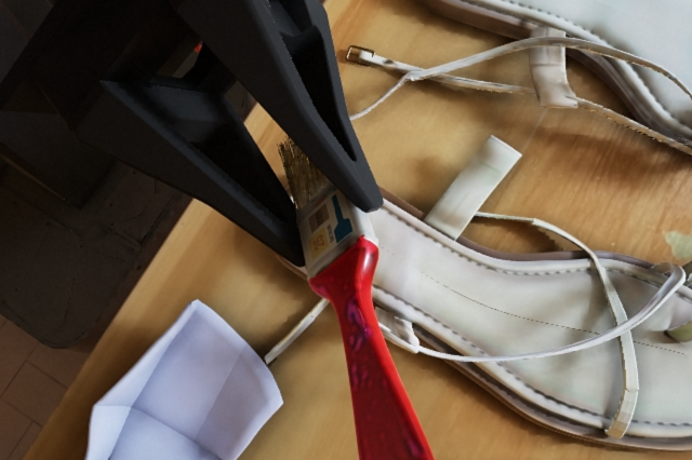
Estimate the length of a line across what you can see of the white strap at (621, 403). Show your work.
Actual span ≈ 4.7 cm
Endpoints: (617, 438), (631, 339)
Span in the image = √((631 - 617)² + (438 - 339)²) = 100 px
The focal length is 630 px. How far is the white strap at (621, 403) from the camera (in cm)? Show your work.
Distance from the camera = focal length × actual span / span in the image = 630 × 4.7 / 100 = 29.6 cm
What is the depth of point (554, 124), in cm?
35.5
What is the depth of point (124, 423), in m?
0.322
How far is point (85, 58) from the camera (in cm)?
18.0
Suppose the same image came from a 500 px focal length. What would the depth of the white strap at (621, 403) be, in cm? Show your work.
Distance from the camera = focal length × actual span / span in the image = 500 × 4.7 / 100 = 23.5 cm
